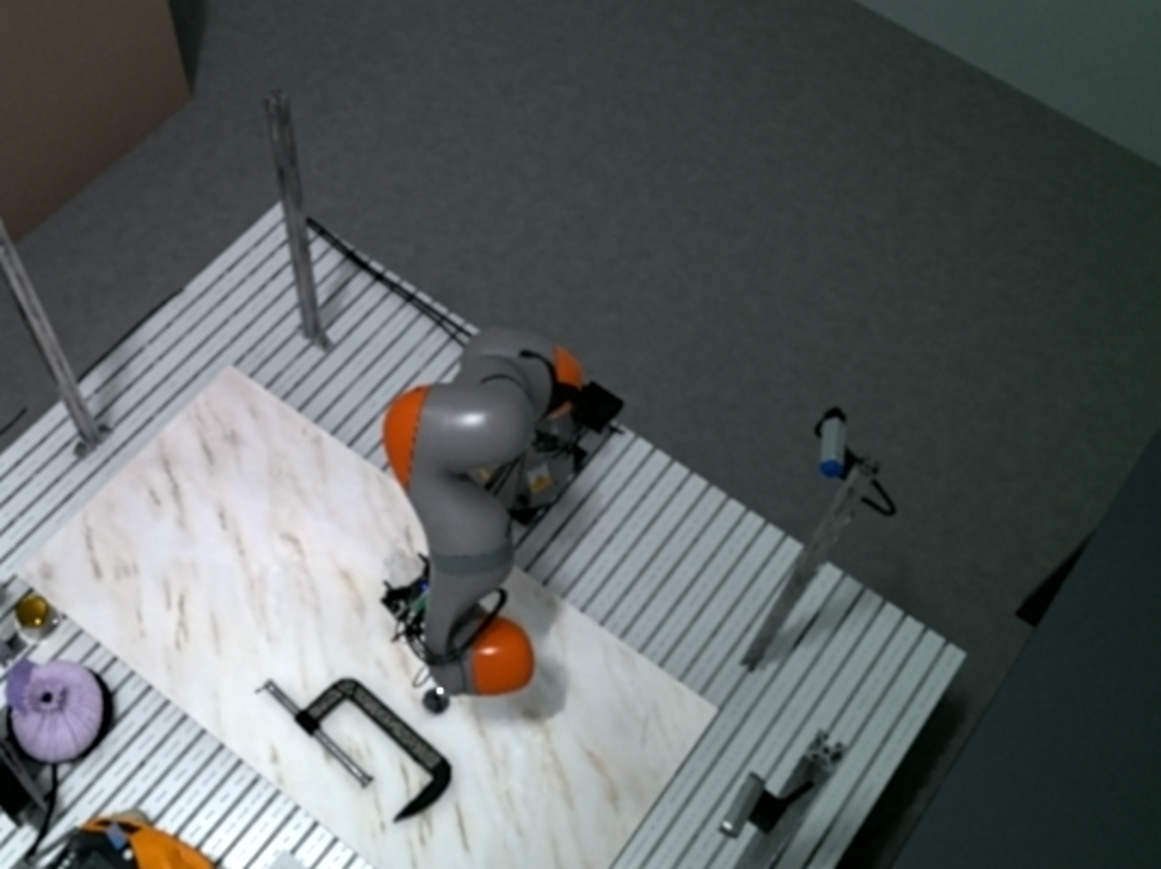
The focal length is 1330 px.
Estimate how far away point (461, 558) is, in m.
2.009
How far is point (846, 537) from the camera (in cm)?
342.8
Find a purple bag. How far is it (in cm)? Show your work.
Location: (44, 733)
Edge pixels: (52, 661), (52, 763)
Apparent size = 763 - 661 = 102 px
Real size ≈ 17.8 cm
Distance from the camera = focal length * real size / apparent size = 1330 * 17.8 / 102 = 232.1 cm
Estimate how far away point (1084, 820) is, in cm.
235.0
